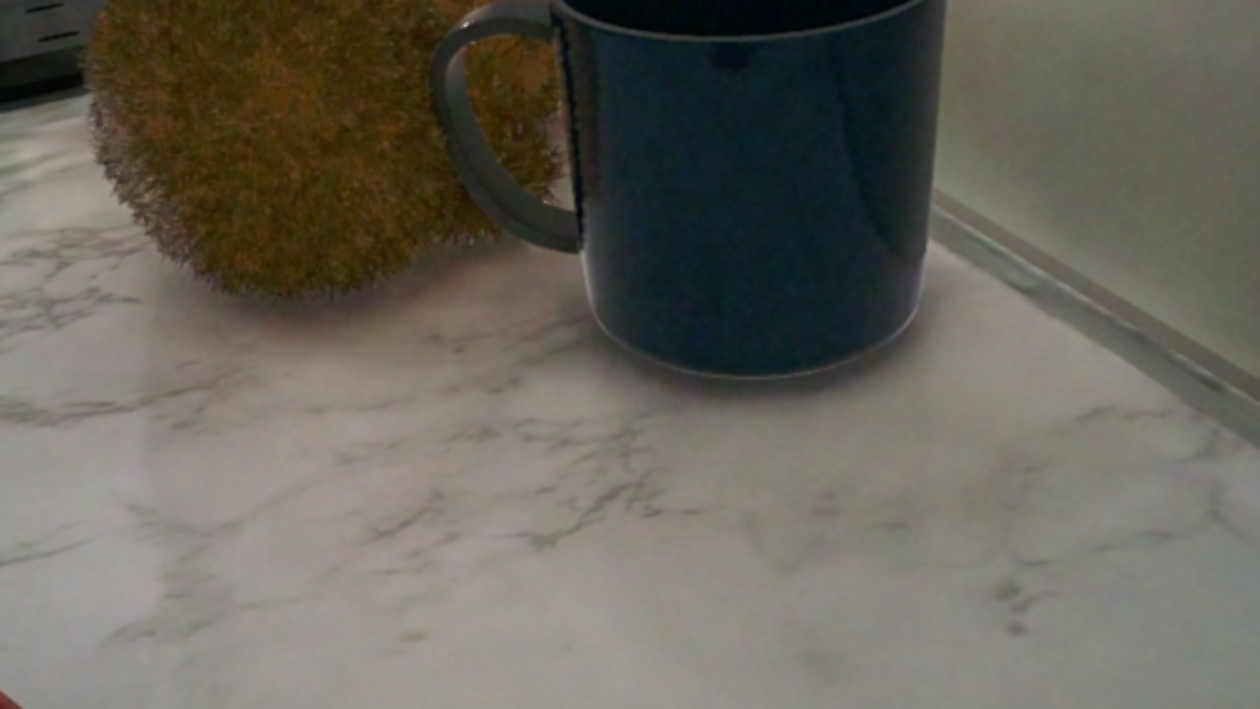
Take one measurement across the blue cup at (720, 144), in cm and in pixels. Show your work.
Physical size: about 12.0 cm
Edge pixels: (436, 122), (933, 161)
Apparent size = sqrt((933 - 436)^2 + (161 - 122)^2) = 499 px
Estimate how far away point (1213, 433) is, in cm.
34.0
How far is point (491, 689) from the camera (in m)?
0.289
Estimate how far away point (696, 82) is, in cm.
33.3
